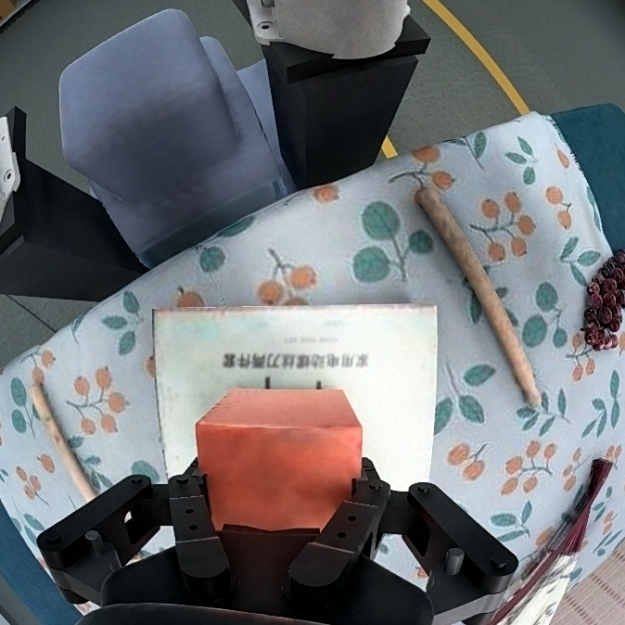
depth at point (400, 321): 0.209 meters
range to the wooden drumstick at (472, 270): 0.247 meters
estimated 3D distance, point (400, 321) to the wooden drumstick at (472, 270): 0.096 meters
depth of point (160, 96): 0.255 meters
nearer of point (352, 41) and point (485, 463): point (352, 41)
